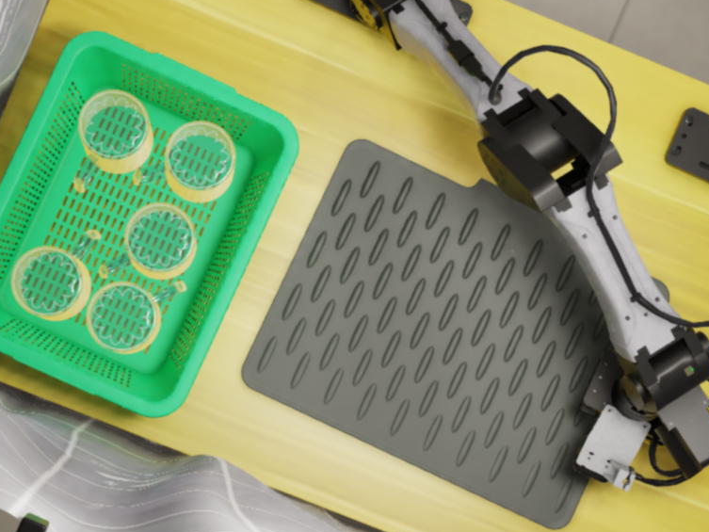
Estimate how far the spot at [207, 419] lies from the green plastic basket near [87, 60] in the physical scene.
(a) 0.41 m
(b) 0.87 m
=> a
Tell me how far into the scene the spot at [578, 312] sits, measured from the camera.
(a) 2.05 m
(b) 1.36 m
=> a
Tell me how far into the scene the clear beer glass near [200, 159] sits, measured from the camera.
(a) 1.88 m
(b) 0.89 m
(c) 0.42 m
(d) 0.20 m
=> a
Where along the depth axis is the spot at [491, 120], counting from the camera?
(a) 13.63 m
(b) 6.89 m
(c) 3.48 m
(d) 1.76 m
=> d
The green plastic basket near [87, 60] is how far from the camera?
(a) 1.94 m
(b) 1.25 m
=> a
Say the depth of the spot at [207, 419].
(a) 2.00 m
(b) 0.95 m
(c) 9.00 m
(d) 4.25 m
=> a
How far is the spot at [300, 236] from where the picture was taken?
(a) 2.02 m
(b) 4.32 m
(c) 19.71 m
(d) 9.23 m
=> a
What's the z-distance of the spot at [202, 456] from the camera?
(a) 5.92 m
(b) 3.36 m
(c) 1.90 m
=> c
